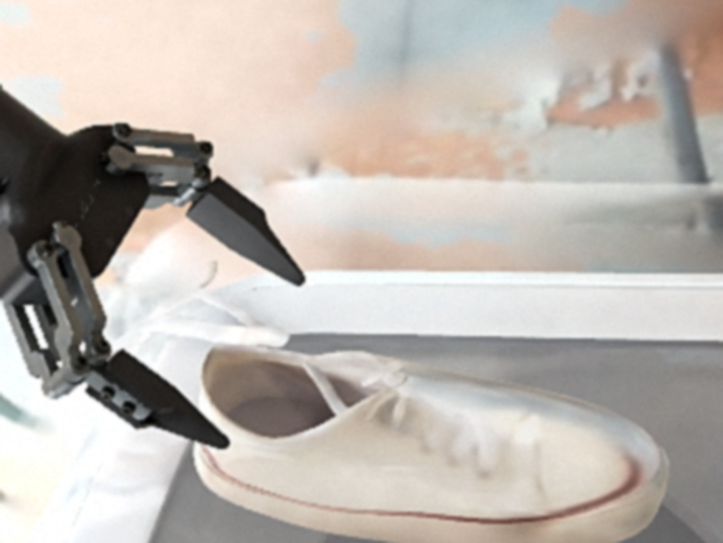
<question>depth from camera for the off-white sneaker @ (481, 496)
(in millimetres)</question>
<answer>roughly 649 mm</answer>
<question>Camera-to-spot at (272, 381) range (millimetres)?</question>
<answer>roughly 724 mm</answer>
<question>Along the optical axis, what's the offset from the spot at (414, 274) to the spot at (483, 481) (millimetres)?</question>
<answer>roughly -154 mm</answer>
